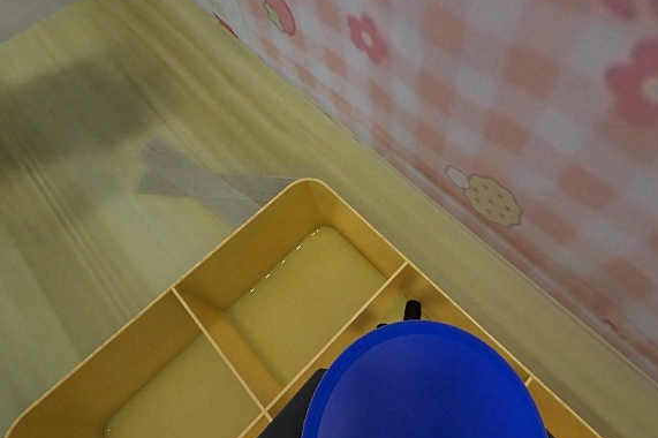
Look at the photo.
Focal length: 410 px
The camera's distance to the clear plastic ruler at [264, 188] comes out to 35.3 centimeters.
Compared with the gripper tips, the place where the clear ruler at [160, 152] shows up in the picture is higher.
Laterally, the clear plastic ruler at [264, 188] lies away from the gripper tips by 11.7 centimeters to the left.
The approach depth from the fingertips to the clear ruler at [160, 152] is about 27.1 centimeters.
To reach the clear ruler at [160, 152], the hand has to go left.
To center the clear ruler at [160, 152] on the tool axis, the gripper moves 22.1 centimeters to the left and 1.5 centimeters down.
